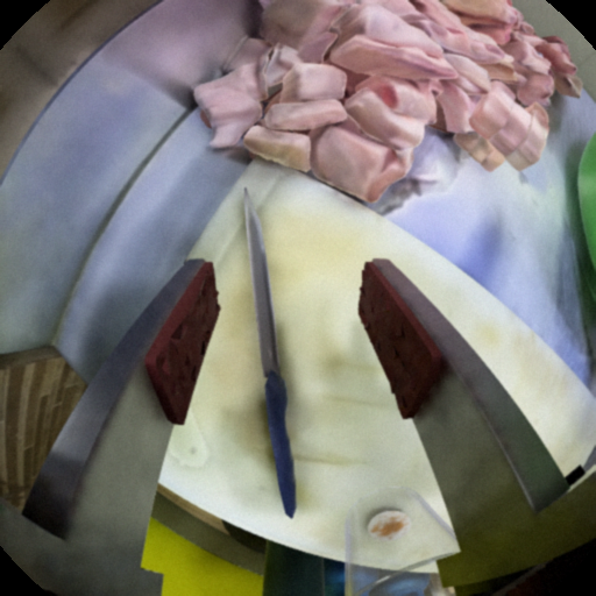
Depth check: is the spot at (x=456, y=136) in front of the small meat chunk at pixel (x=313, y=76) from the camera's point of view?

No

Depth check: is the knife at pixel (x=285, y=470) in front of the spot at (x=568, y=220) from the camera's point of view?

Yes

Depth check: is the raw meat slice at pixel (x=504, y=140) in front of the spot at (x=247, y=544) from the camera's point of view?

Yes

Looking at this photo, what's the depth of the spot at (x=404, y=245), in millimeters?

Maybe 160 mm.

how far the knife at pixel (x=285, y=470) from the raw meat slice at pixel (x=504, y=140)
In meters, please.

About 0.261 m, straight-line.

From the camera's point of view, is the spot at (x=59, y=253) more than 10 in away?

No

